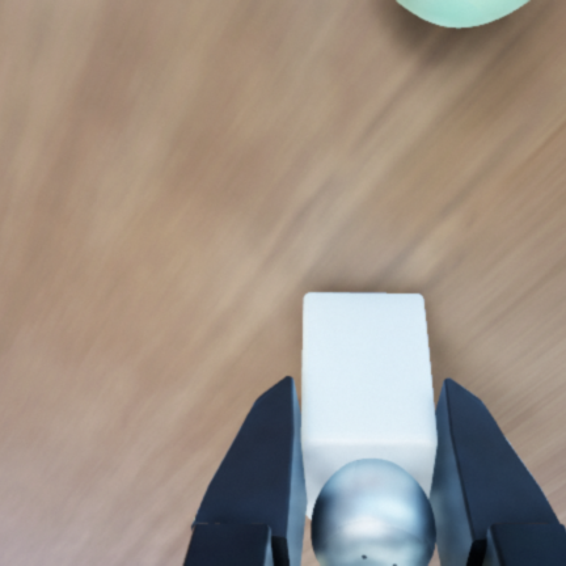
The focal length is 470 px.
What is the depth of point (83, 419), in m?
0.175
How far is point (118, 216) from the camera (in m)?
0.133
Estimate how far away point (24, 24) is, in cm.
10.9
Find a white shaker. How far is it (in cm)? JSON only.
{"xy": [349, 493], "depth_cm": 9.1}
